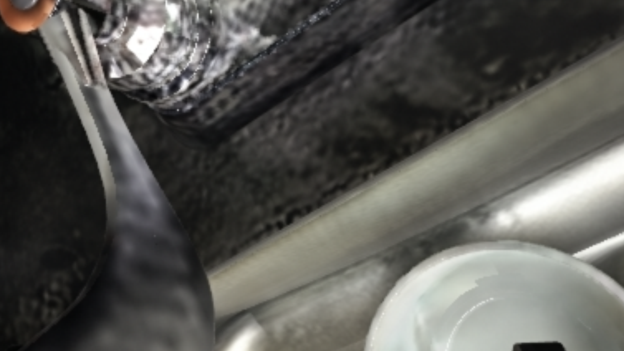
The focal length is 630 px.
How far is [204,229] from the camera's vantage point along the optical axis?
0.19 metres

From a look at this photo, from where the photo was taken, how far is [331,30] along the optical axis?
15.8 centimetres

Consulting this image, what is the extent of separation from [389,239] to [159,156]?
0.13 meters

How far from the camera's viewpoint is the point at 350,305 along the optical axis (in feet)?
1.06

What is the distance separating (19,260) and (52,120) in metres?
0.05

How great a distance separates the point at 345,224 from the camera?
0.23 m

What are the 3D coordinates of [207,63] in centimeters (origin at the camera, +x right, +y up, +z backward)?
(-2.7, 2.9, -16.1)

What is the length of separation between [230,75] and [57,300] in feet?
0.35

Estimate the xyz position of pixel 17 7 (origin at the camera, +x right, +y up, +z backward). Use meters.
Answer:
(-0.061, 0.035, -0.128)

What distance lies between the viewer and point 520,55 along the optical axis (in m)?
0.15

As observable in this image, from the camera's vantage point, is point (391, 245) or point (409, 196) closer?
point (409, 196)

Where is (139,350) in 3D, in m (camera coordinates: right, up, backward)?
(-0.027, -0.027, -0.098)

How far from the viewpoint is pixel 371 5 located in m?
0.15

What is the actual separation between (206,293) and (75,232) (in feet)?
0.35

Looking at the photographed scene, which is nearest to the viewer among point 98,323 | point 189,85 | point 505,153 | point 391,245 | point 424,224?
point 98,323

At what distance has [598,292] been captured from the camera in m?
0.25

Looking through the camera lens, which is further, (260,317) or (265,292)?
(260,317)

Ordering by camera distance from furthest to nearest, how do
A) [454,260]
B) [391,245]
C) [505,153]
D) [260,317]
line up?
[260,317]
[391,245]
[454,260]
[505,153]

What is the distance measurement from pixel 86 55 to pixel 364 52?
0.07 metres

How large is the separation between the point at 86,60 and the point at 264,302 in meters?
0.23

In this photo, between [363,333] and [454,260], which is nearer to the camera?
[454,260]

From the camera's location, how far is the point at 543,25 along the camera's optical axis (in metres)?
0.15

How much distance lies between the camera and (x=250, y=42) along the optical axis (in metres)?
0.16
